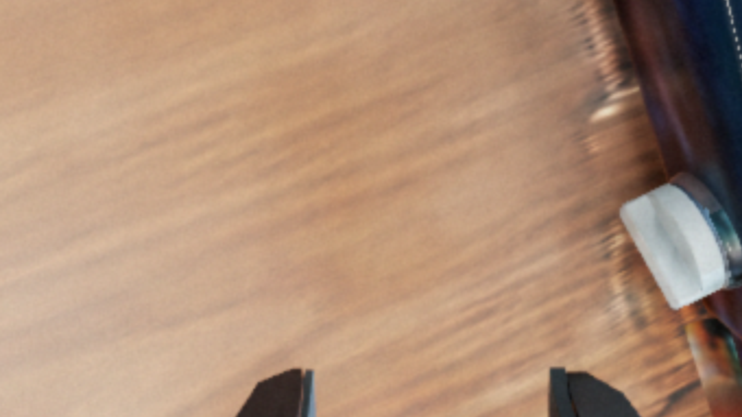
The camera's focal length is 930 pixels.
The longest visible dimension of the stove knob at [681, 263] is 2.7 cm.
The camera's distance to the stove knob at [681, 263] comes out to 21.6 cm.
